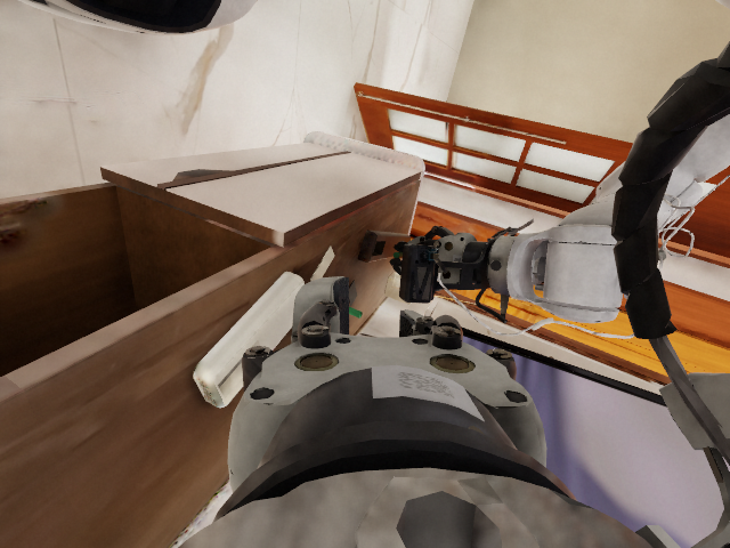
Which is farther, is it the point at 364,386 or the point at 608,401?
the point at 608,401

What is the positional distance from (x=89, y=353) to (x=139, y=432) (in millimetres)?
88

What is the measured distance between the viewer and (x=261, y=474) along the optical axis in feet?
0.157

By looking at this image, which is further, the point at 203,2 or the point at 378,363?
the point at 203,2

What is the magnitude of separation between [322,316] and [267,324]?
0.211m

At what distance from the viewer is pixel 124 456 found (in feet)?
0.817

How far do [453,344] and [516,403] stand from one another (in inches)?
1.29

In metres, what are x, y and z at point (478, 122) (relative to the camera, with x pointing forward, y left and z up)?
(1.670, -0.541, 0.720)

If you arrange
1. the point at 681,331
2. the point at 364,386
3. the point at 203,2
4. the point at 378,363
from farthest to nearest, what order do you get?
the point at 681,331
the point at 203,2
the point at 378,363
the point at 364,386

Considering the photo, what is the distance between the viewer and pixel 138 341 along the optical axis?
22.6 centimetres

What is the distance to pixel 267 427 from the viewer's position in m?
0.078

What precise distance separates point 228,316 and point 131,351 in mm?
86

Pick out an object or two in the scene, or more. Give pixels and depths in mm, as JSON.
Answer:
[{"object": "cabinet drawer", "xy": [316, 192], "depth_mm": 475}]

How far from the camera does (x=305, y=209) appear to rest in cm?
40.7

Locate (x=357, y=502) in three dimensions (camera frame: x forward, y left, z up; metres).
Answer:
(0.031, 0.001, -0.020)

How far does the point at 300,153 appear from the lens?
2.246 feet

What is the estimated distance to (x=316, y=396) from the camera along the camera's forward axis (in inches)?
2.78

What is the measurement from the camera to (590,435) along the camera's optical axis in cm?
44.2
